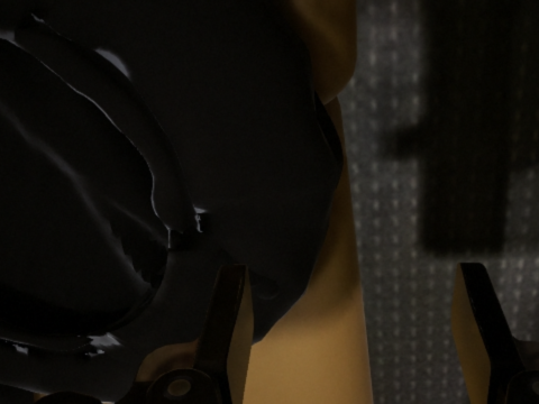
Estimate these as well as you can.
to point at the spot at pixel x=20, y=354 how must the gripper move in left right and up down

left by 13.8 centimetres; down by 7.7 centimetres

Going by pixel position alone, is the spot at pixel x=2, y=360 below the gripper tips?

yes

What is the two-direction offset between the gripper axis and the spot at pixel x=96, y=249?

left by 10.6 centimetres; down by 3.8 centimetres

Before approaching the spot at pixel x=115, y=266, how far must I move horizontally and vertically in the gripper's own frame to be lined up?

left by 9.9 centimetres; down by 4.6 centimetres

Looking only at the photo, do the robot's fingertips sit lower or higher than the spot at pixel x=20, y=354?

higher

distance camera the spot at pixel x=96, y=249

23.7 centimetres

